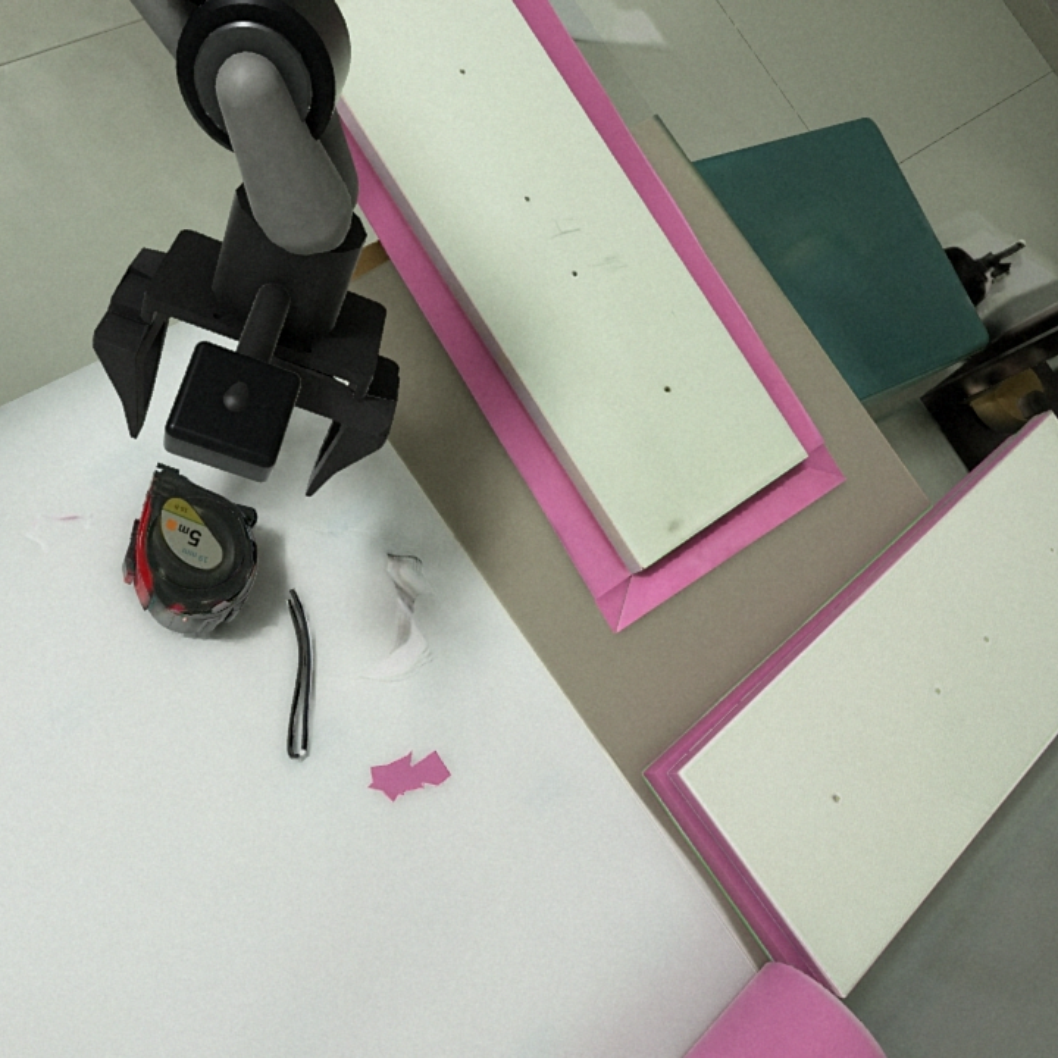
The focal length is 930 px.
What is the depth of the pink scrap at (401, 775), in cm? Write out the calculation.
Physical size ~ 4.7 cm
Endpoints: (367, 788), (442, 761)
Apparent size = sqrt((442 - 367)**2 + (788 - 761)**2) = 80 px
Distance from the camera = focal length * physical size / apparent size = 930 * 4.7 / 80 = 54.6 cm
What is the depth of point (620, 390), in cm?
65.0
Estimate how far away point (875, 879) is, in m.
0.598
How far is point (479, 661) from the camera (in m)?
0.587
